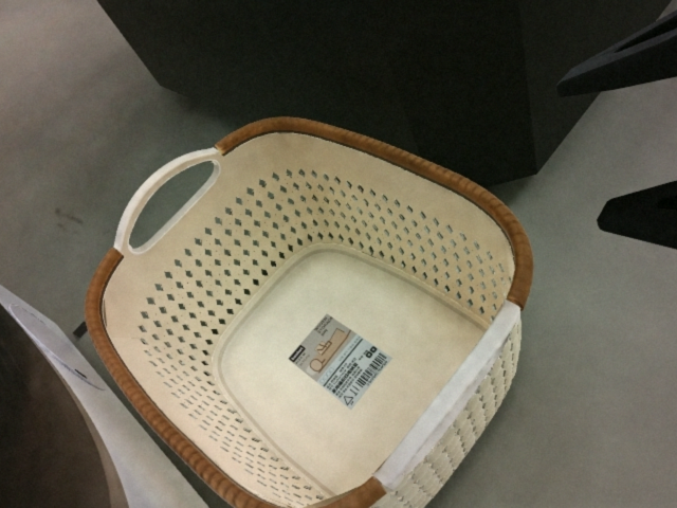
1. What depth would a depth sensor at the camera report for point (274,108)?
23.0 inches.
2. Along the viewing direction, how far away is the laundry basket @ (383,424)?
17.1 inches.
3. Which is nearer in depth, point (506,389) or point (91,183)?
Point (506,389).
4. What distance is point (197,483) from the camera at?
18.6 inches.
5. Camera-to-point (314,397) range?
18.4 inches.
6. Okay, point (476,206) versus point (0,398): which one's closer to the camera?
Point (0,398).
